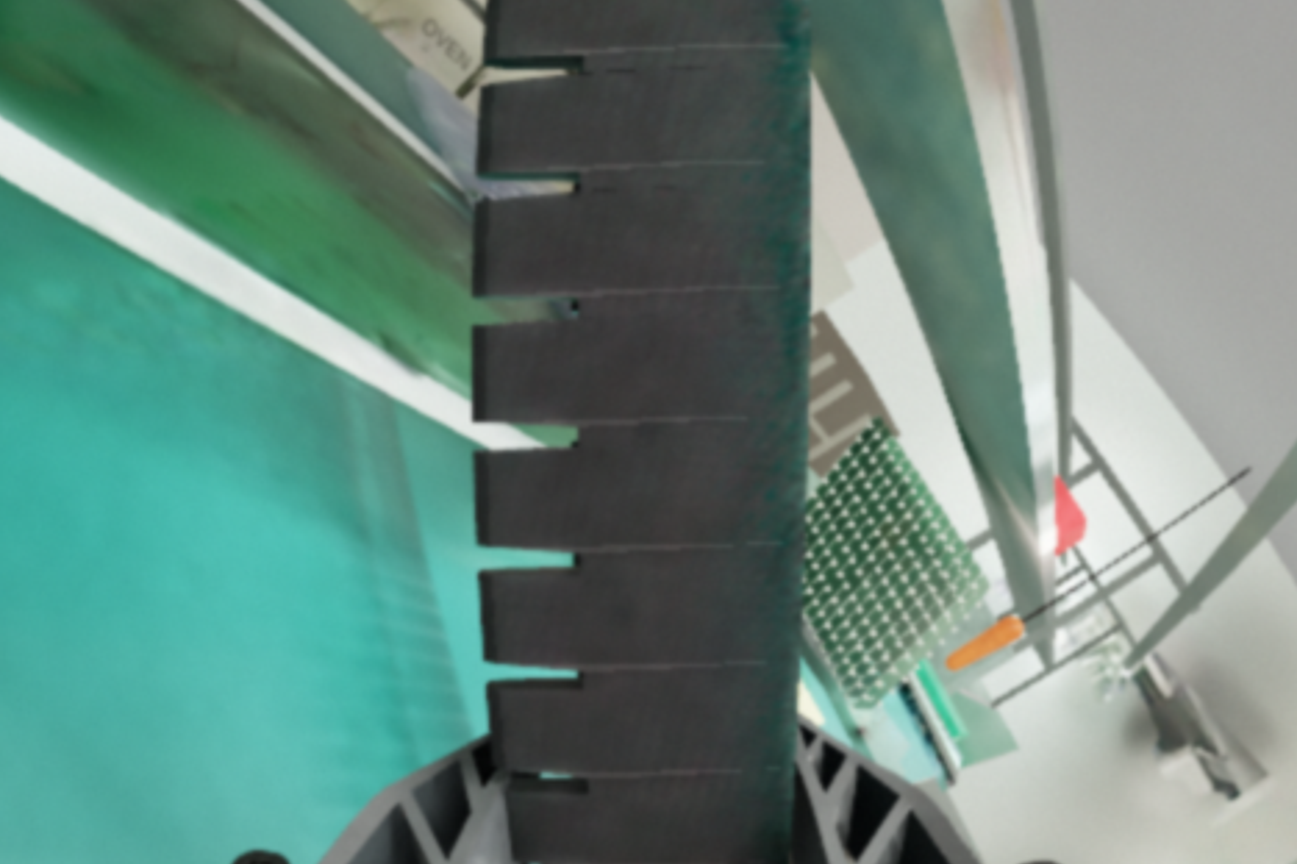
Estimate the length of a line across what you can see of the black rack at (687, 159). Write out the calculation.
True size: about 4.0 cm
Edges: (472, 365), (810, 365)
Apparent size = 810 - 472 = 338 px
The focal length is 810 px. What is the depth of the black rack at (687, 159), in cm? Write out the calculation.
Depth = focal length * true size / apparent size = 810 * 4.0 / 338 = 9.6 cm
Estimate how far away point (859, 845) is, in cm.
11.0
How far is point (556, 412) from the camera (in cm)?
9.3
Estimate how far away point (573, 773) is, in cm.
10.0
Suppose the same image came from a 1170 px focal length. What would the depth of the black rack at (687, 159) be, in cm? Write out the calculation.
Depth = focal length * true size / apparent size = 1170 * 4.0 / 338 = 13.8 cm
